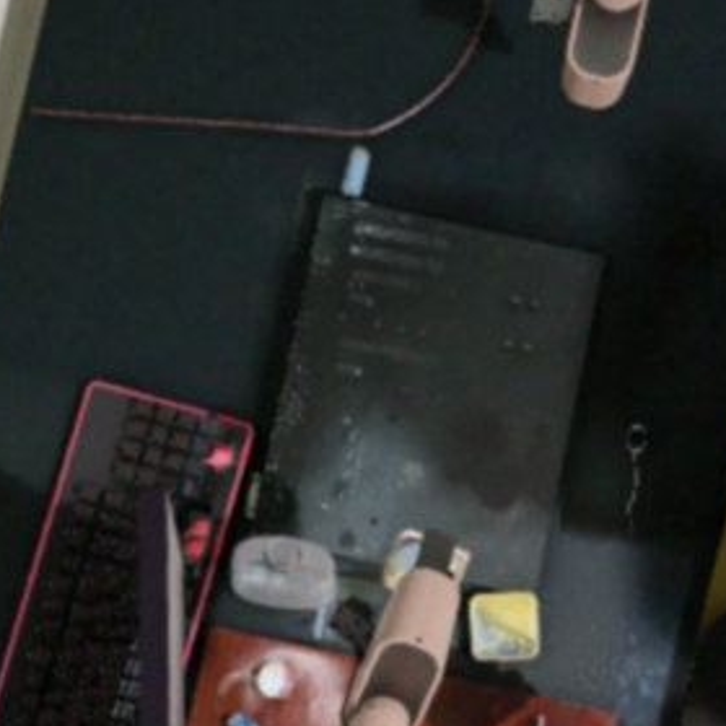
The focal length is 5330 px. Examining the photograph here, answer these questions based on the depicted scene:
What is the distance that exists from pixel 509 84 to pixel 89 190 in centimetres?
36.9

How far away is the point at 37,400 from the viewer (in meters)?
4.48

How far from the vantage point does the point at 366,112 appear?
178.57 inches

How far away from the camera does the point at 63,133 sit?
14.865ft

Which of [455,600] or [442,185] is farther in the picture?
[442,185]

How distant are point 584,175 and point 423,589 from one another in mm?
643

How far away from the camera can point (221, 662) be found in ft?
14.51

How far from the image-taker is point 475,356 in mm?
4468

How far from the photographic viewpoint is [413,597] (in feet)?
13.07

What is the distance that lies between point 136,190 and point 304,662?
43.2 centimetres

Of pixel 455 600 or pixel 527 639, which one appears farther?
pixel 527 639

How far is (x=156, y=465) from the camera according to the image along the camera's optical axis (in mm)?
4449

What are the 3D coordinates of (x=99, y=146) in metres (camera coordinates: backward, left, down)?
(-4.529, 0.224, -0.184)

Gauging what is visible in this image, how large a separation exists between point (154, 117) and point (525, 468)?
438 millimetres

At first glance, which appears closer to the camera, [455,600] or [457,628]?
[455,600]

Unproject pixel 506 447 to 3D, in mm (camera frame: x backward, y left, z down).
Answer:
(-4455, -120, 70)

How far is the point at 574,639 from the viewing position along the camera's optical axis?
14.580 ft
